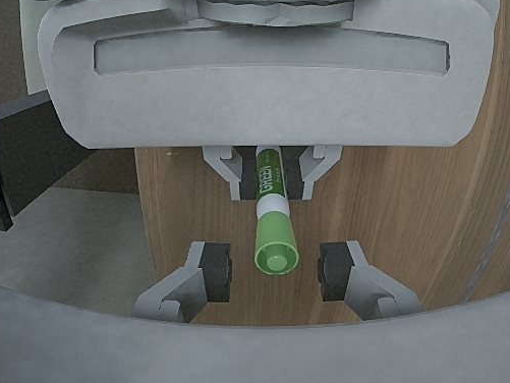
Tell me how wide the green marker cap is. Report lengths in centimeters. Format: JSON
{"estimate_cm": 1.6}
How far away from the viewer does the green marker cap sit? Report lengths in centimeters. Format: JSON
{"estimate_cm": 11.0}
